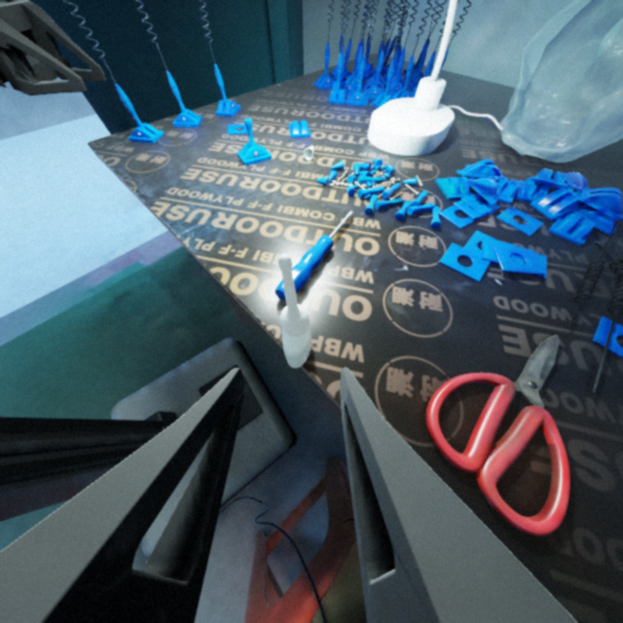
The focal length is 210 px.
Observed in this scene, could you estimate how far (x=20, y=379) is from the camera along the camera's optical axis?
93.6 cm

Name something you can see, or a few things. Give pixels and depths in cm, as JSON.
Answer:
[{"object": "white glue bottle", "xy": [302, 345], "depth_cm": 13.4}, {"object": "white desk lamp", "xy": [421, 124], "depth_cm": 31.9}, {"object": "red scissors", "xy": [496, 455], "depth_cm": 13.1}, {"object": "blue screwdriver", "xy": [305, 266], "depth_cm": 19.3}, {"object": "blue toy", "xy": [187, 120], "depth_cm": 36.5}]

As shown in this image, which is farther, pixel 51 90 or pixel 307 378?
pixel 307 378

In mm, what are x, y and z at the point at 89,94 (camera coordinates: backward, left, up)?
(-689, 747, 728)

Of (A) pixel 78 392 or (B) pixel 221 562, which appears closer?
(B) pixel 221 562

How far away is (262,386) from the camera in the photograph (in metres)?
0.760

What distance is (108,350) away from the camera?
1.002 metres

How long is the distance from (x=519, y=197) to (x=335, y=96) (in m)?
0.395

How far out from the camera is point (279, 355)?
995mm

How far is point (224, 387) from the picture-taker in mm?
79

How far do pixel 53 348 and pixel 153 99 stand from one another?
1199mm

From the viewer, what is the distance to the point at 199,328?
3.483 ft

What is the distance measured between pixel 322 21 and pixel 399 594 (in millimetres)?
978

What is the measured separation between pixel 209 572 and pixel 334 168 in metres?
1.160

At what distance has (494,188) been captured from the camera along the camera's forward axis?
0.246 metres

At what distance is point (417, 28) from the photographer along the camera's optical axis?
21.31 inches

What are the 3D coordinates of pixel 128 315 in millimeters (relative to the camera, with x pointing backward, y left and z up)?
(-1094, 973, -23)

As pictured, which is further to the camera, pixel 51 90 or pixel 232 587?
pixel 232 587
